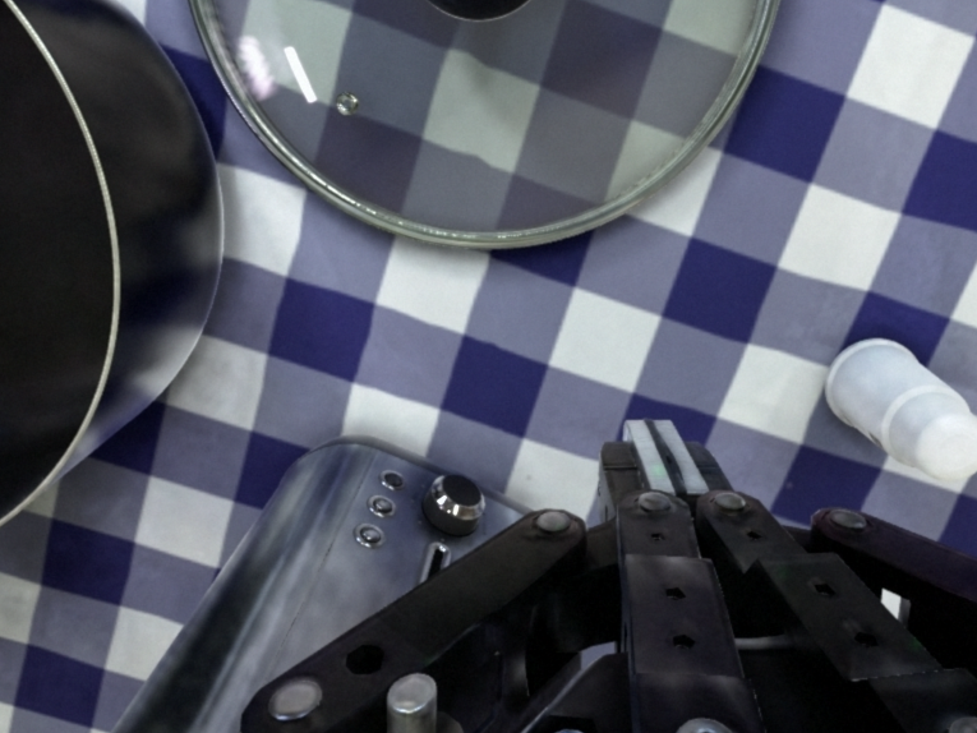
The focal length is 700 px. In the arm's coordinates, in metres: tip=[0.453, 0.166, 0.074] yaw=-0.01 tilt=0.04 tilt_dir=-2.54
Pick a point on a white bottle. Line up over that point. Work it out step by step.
White bottle: pixel (903, 408)
Going straight down, the gripper lands at: (592, 290)
Gap right in the image ~ 0.123 m
Gap up in the image ~ -0.035 m
Image right, in the arm's axes = (cos(yaw), sin(yaw)) = (cos(-0.01), sin(-0.01)) = (1.000, -0.010)
Image up, in the arm's axes = (-sin(yaw), cos(yaw)) = (0.010, 1.000)
Move = gap right * image right + gap up * image up = 0.123 * (1.000, -0.010) + (-0.035) * (0.010, 1.000) = (0.123, -0.036) m
Target = tip + move = (0.453, 0.166) + (0.123, -0.036) = (0.576, 0.130) m
Distance to move = sqrt(0.123**2 + (-0.036)**2) = 0.128 m
Lined up to begin with (within 0.02 m)? 0.128 >= 0.02, so no
